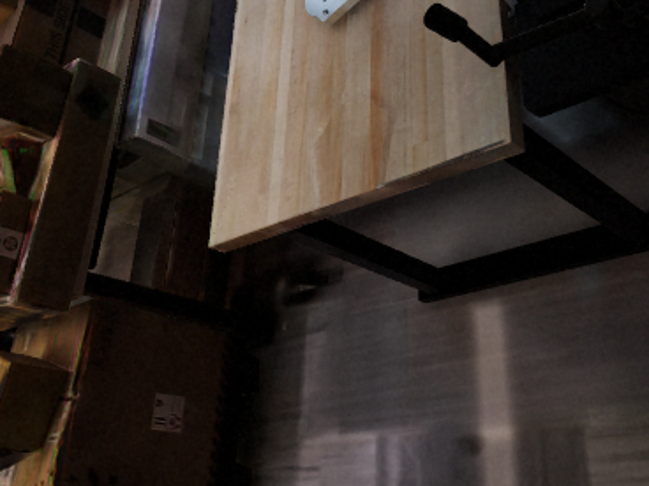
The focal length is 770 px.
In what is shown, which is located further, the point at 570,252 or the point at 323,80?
the point at 570,252

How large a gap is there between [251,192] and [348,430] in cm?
90.5

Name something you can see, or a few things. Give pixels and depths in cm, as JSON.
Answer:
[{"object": "large brown box", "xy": [166, 437], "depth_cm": 225.5}, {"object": "long carton", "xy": [89, 124], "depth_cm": 214.9}]

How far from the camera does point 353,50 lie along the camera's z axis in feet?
4.948

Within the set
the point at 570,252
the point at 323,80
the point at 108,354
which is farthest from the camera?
the point at 108,354

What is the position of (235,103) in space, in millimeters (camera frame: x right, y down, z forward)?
(-203, -325, 1761)

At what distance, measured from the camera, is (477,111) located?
1.229m

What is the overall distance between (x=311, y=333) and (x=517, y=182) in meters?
0.820

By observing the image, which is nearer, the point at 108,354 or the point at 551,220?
the point at 551,220

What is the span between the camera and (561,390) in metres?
1.790

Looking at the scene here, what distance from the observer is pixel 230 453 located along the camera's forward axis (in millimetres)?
2375

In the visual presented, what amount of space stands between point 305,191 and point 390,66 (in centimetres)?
29.0

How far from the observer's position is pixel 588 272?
182.0 centimetres

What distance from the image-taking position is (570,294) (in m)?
1.837

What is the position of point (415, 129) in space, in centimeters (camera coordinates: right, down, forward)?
(16.0, -19.9, 132.0)

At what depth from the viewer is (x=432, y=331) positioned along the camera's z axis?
2104 millimetres

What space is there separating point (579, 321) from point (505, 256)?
0.256 metres

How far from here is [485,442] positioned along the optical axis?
189.6cm
